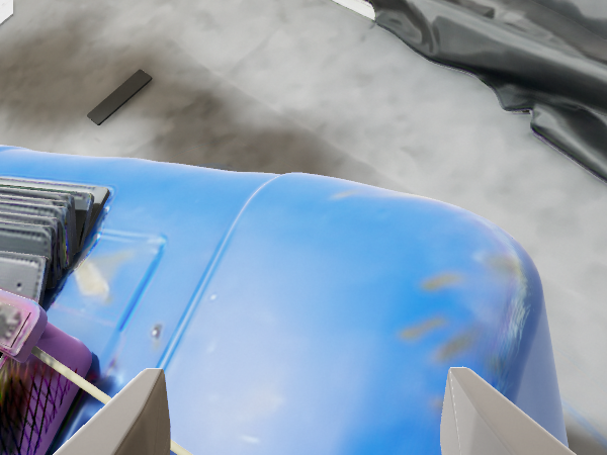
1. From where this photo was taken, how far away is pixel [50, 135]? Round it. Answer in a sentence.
It's roughly 74 centimeters from the lens.
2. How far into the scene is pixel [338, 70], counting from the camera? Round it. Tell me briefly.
Looks like 66 centimeters.
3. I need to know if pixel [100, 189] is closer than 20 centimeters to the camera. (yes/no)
No
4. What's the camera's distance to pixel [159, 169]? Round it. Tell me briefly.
32 centimeters from the camera.
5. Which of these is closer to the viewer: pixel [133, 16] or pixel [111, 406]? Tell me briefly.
Pixel [111, 406].
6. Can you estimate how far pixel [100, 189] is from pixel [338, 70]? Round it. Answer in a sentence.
I get 39 centimeters.
